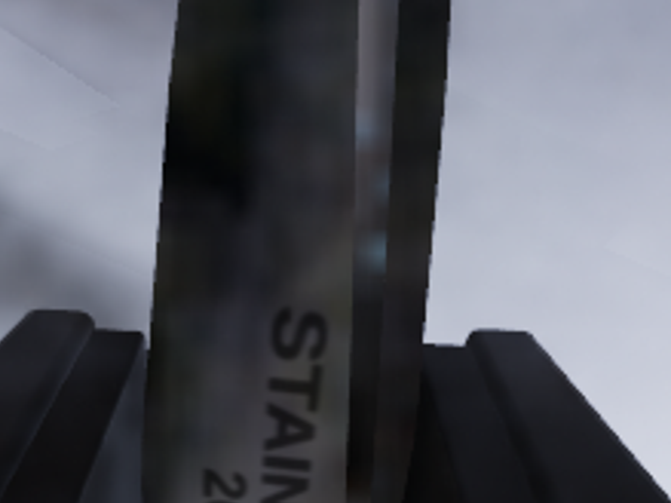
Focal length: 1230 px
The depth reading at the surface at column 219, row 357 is 2.4 inches.
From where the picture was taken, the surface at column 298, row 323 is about 2.4 inches away.
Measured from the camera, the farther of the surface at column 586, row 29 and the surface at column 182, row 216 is the surface at column 586, row 29.
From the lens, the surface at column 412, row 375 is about 2.5 inches away.
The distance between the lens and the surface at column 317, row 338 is 2.4 inches.
